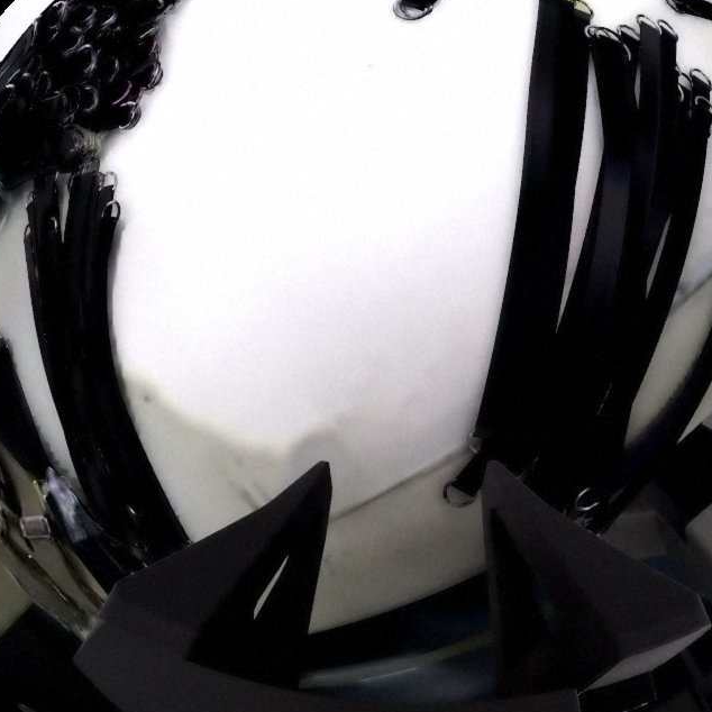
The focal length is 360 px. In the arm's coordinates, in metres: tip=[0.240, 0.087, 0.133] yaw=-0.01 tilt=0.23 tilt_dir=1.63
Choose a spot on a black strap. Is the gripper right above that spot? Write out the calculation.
Black strap: at (538, 348)
Where the gripper would land: (412, 380)
Offset right in the image ≈ 0.075 m
Offset up in the image ≈ 0.024 m
Image right, in the arm's axes = (cos(yaw), sin(yaw)) = (cos(-0.01), sin(-0.01)) = (1.000, -0.010)
Image up, in the arm's axes = (-sin(yaw), cos(yaw)) = (0.010, 1.000)
Move = offset right * image right + offset up * image up = 0.075 * (1.000, -0.010) + 0.024 * (0.010, 1.000) = (0.075, 0.023) m
Target = tip + move = (0.240, 0.087) + (0.075, 0.023) = (0.315, 0.110) m
Distance to move = sqrt(0.075^2 + 0.023^2) = 0.078 m
Lined up (within 0.02 m)? 0.078 >= 0.02, so no
